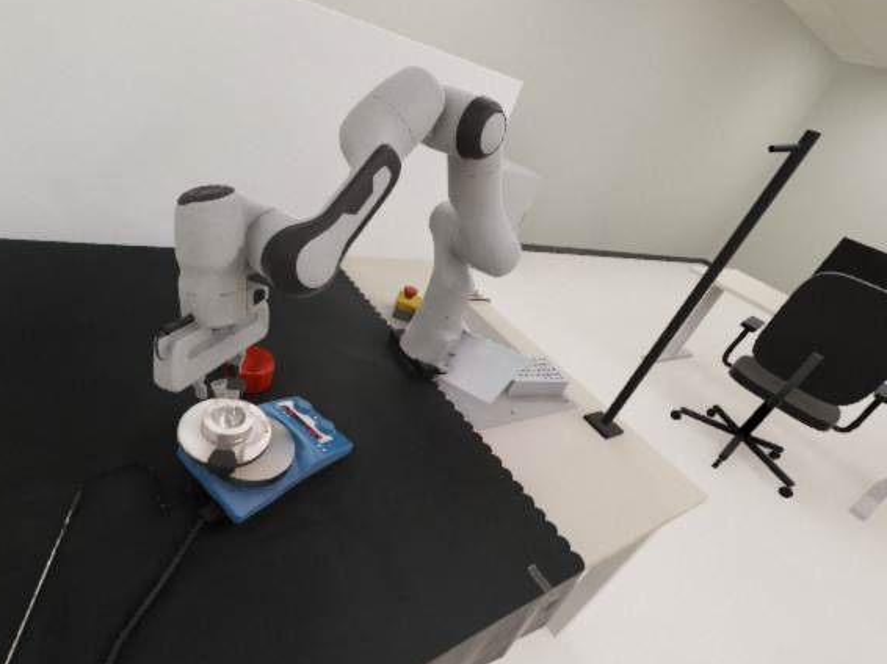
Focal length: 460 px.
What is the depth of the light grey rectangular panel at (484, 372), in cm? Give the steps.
Real span ~ 14.6 cm
Edges: (474, 395), (499, 344)
Span in pixels = sqrt((499 - 474)**2 + (395 - 344)**2) = 57 px
Depth = focal length * real span / span in pixels = 460 * 14.6 / 57 = 117.8 cm
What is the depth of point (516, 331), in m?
1.59
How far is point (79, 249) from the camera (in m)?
1.21
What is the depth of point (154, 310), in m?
1.09
